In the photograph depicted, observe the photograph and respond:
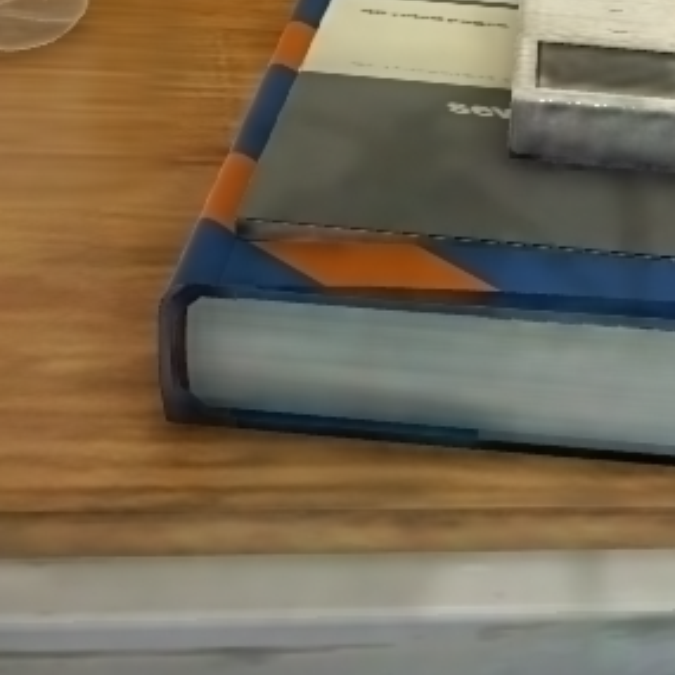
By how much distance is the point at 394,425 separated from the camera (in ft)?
0.839

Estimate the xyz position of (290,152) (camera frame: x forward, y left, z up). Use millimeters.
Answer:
(279, 9, 37)

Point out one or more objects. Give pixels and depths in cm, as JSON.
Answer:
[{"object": "grey book", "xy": [330, 164], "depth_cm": 27.5}, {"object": "white remote", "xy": [590, 13], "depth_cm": 31.4}]

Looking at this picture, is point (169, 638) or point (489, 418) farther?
point (489, 418)

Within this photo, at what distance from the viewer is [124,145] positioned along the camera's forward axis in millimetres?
362

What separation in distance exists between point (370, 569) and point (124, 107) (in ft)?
0.611

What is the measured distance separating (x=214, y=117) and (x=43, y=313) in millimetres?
107

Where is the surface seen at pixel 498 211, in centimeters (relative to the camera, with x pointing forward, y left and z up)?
(25.9, -3.0, 2.4)

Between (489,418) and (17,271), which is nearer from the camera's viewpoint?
(489,418)

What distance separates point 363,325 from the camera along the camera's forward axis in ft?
0.813

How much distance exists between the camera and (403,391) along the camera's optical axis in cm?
25.3

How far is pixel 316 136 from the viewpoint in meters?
0.286

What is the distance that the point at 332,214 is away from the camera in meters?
0.257

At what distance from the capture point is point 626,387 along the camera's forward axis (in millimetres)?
247

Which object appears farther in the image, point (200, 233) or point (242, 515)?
point (200, 233)

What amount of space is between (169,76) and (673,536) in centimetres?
22.1

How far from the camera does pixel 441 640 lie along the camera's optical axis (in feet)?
0.772

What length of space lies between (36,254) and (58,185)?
0.034 meters
